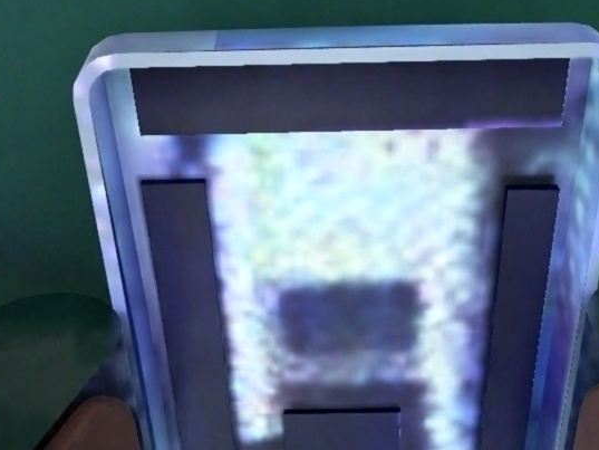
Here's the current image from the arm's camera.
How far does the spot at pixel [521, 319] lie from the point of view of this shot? 125 mm.
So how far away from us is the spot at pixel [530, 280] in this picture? About 122 mm.
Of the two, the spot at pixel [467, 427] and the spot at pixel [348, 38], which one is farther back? The spot at pixel [467, 427] is deeper.
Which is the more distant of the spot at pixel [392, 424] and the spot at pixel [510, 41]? The spot at pixel [392, 424] is the farther one.
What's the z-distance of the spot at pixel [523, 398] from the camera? Close to 133 mm.
